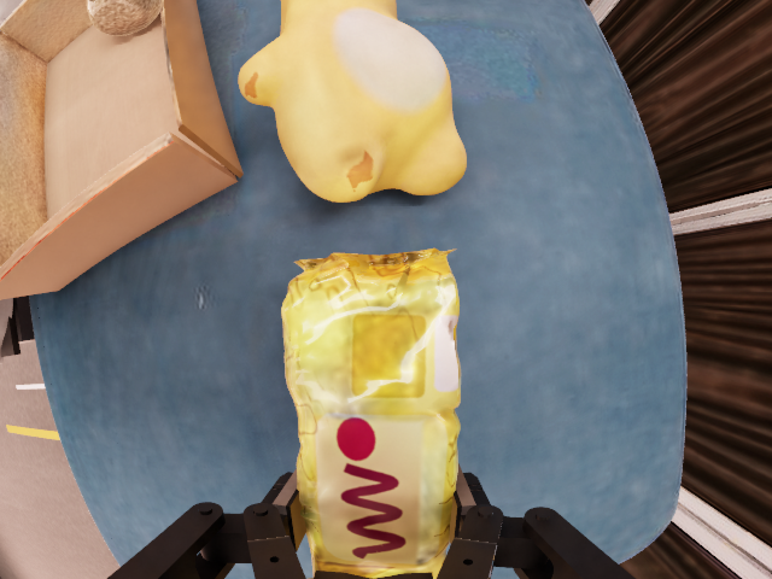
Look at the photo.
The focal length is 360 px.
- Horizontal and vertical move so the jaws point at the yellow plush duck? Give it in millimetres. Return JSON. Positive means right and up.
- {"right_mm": -2, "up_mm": 176}
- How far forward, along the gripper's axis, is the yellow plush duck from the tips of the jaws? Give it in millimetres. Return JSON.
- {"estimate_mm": 34}
